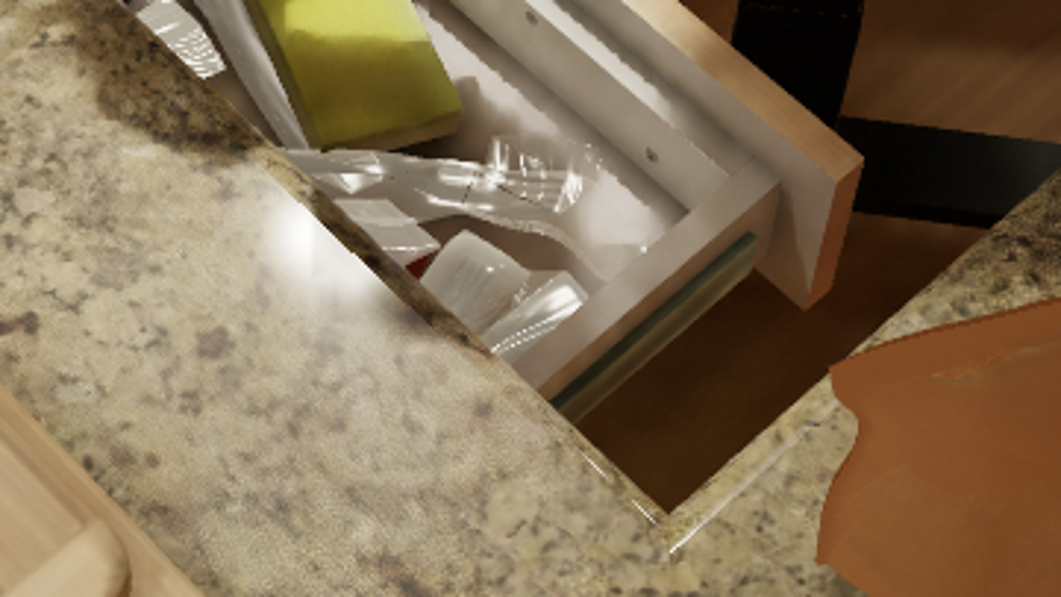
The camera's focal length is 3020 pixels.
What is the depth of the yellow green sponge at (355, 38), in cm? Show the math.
Real span ≈ 7.4 cm
Edges: (276, 74), (417, 10)
Span in the image = √((417 − 276)² + (74 − 10)²) = 155 px
Distance from the camera = focal length × real span / span in the image = 3020 × 7.4 / 155 = 144.2 cm
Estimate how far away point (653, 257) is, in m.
1.316
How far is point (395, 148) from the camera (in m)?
1.401
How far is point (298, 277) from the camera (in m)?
1.233
